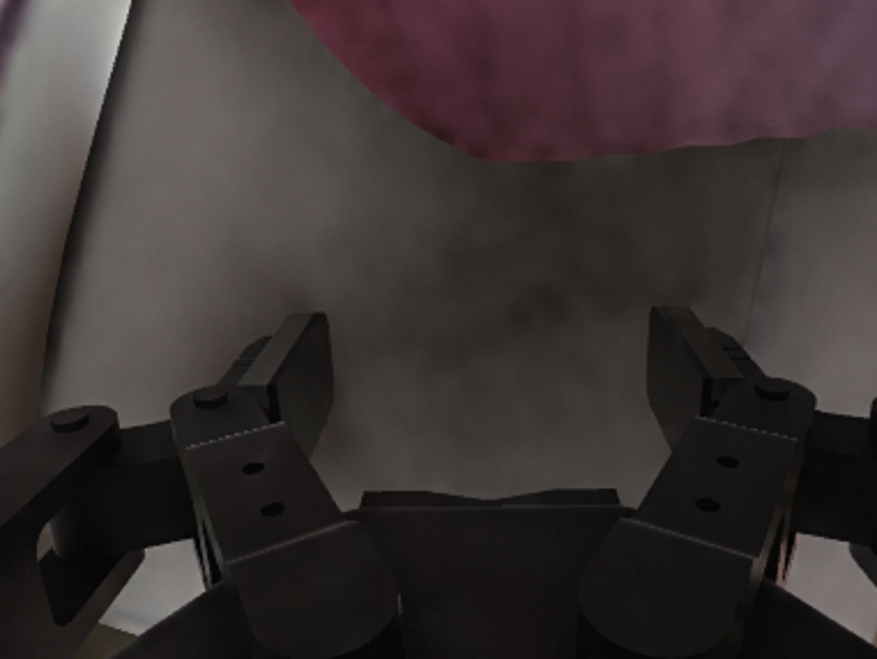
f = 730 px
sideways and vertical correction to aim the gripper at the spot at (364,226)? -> left by 3.3 cm and up by 1.5 cm
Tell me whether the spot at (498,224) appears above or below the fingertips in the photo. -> above
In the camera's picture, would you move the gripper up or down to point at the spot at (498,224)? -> up
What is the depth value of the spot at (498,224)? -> 19.5 cm
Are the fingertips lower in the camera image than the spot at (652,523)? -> no
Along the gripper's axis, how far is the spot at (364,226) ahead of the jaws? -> 4.8 cm
